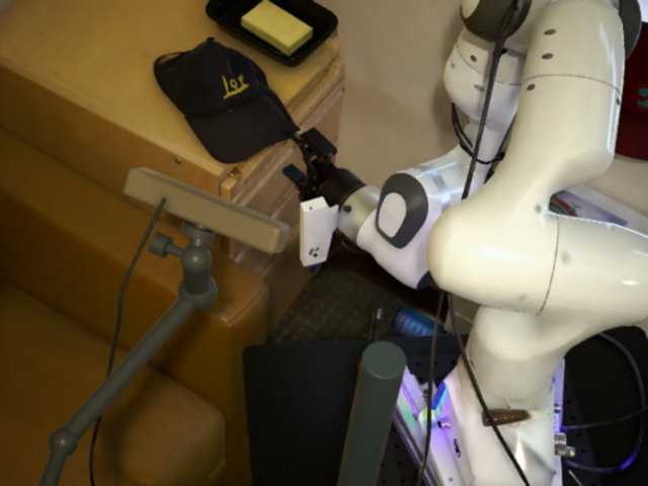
From this vantage point, how far off is the yellow sponge at (258, 19)? (Unit: metres) Roughly is fine. Answer: Close to 2.0 m.
Depth reading at the dark cap at (245, 113)? (Unit: metres) Roughly is fine. Answer: About 1.8 m.
What's the distance from my viewpoint to point (6, 225)? (Unit: metres) Roughly is fine. Answer: That's 1.9 m.
Figure out the depth difference between point (94, 181) and the closer point (155, 195)
(Unit: metres) Roughly is fine. Answer: Roughly 0.7 m farther from the camera.
Estimate the distance that separates the dark cap at (245, 113) and the yellow sponge at (258, 19). (Unit: metres) Roughly is fine. Answer: 0.3 m
